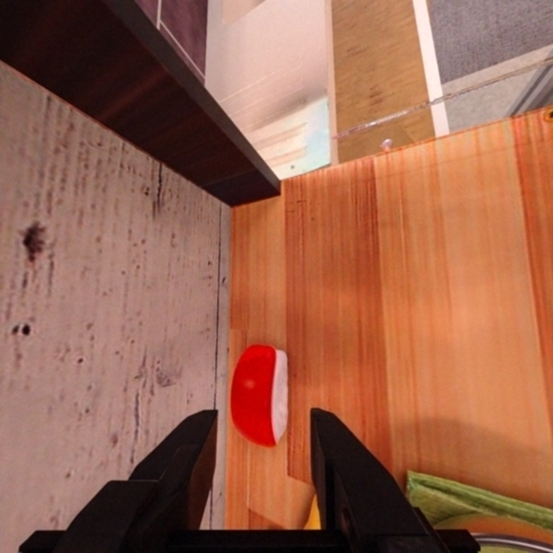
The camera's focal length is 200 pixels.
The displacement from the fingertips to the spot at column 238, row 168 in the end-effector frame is 1.7 centimeters left, 13.3 centimeters up and 2.1 centimeters forward.
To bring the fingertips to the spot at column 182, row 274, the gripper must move 5.2 centimeters left, 7.2 centimeters up and 3.1 centimeters forward.
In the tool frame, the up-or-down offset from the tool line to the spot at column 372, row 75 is 32.5 centimeters up.
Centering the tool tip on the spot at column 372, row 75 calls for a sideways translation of 12.2 centimeters right.
